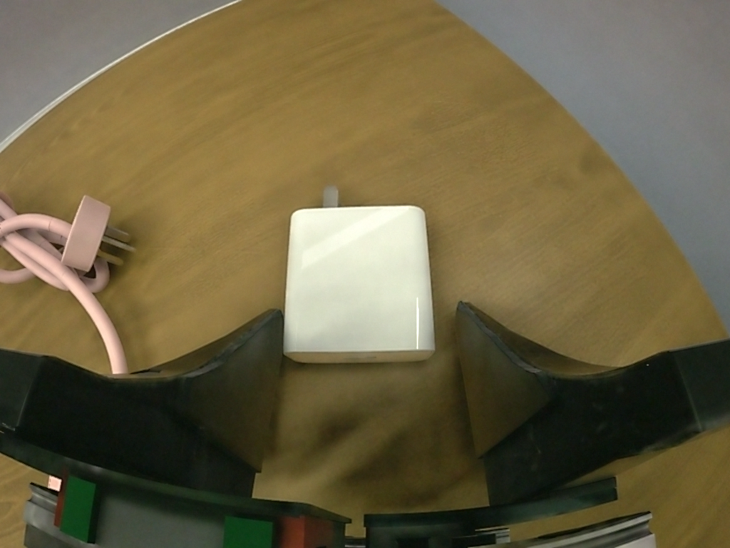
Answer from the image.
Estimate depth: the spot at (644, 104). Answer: about 17.5 cm
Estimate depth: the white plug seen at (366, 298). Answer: about 13.1 cm
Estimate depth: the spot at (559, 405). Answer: about 6.4 cm
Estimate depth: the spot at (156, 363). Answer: about 15.7 cm
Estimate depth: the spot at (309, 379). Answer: about 15.3 cm
